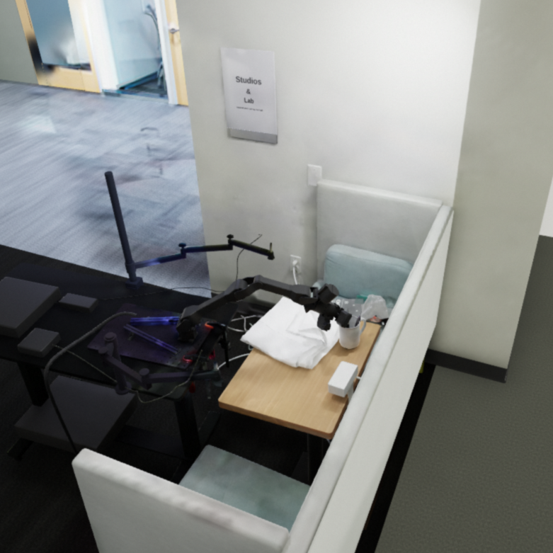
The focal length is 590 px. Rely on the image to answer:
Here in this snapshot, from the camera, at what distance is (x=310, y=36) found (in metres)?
2.716

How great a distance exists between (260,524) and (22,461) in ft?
6.669

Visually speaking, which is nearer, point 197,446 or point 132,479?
point 132,479

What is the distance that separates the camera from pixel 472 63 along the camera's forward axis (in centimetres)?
247.5

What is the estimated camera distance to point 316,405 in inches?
89.55

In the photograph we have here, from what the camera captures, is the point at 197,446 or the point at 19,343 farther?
the point at 197,446

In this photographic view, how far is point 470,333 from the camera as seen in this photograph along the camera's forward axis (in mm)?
3261

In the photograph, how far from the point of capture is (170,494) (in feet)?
5.227

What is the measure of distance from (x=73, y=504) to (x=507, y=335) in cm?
234.5

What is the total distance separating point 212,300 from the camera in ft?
7.794

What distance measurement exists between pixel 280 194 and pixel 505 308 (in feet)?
4.460

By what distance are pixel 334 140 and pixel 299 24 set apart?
1.915 feet

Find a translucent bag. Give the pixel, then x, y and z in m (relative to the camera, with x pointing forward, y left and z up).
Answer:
(370,304), at (3.028, -0.485, -0.144)

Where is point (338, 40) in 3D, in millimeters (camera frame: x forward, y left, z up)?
(2668, -288, 1094)

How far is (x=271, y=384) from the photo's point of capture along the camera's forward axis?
2384 millimetres

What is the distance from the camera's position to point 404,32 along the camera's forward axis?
252.5 centimetres

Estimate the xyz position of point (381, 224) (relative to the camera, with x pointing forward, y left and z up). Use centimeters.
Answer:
(303.5, -54.4, 26.9)

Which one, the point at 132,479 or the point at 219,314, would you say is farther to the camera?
the point at 219,314
